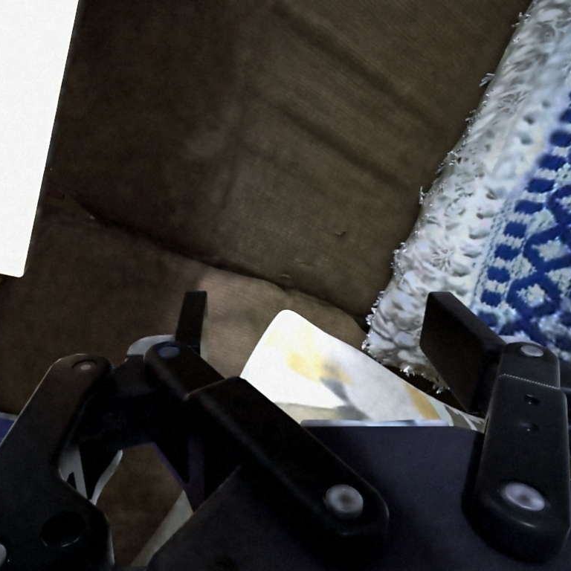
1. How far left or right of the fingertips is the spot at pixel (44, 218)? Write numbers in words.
two hundred three millimetres left
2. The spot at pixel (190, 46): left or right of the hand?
left
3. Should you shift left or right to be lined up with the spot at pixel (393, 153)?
right
